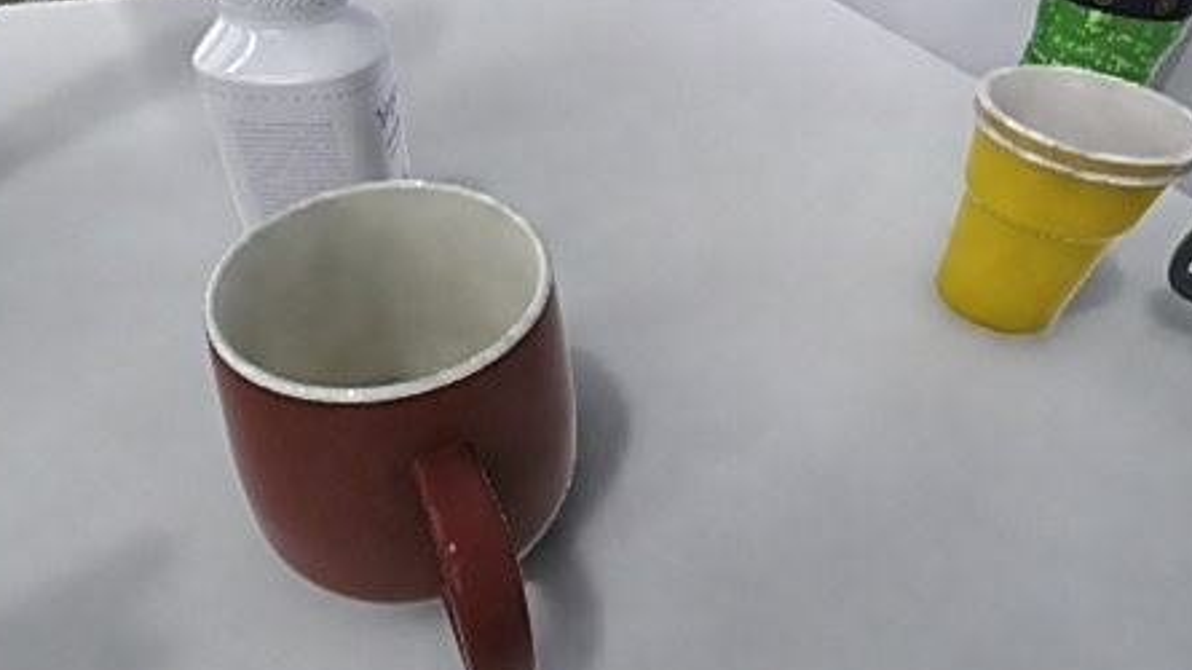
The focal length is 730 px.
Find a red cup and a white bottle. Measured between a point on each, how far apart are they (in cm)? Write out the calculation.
Red cup: pixel (403, 371), depth ≈ 25.4 cm
White bottle: pixel (271, 119), depth ≈ 24.2 cm
Difference in the image plane ≈ 9.3 cm
Depth difference = 25.4 - 24.2 = 1.2 cm
Distance = √(difference in the image plane² + depth difference²) = √(9.3² + 1.2²) = 9.4 cm
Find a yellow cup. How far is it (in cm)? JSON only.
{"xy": [1131, 143], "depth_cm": 28.0}
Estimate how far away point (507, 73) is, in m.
0.461
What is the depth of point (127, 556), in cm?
21.1
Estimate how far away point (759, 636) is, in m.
0.202
